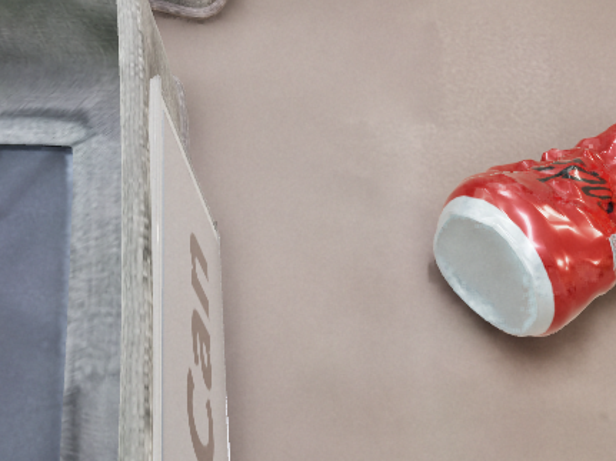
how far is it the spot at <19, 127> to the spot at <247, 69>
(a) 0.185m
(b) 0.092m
b
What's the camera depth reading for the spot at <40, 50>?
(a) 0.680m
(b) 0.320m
b
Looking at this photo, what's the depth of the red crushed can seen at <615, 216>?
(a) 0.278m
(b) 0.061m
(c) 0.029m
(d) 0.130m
a
